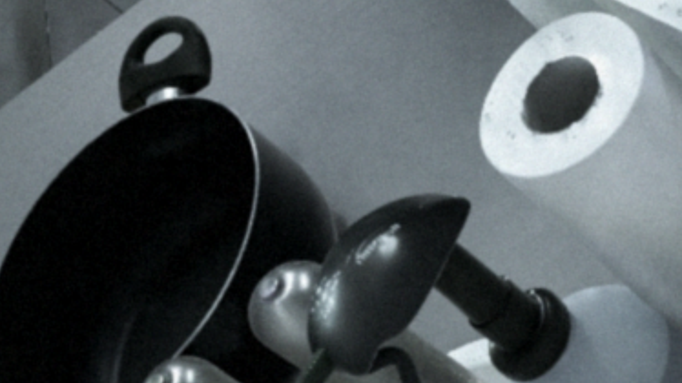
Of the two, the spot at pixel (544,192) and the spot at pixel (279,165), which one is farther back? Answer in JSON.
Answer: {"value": "spot at pixel (279,165)"}
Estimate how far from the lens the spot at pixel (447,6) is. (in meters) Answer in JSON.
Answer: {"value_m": 1.56}
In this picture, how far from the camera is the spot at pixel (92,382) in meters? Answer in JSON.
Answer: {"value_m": 1.58}
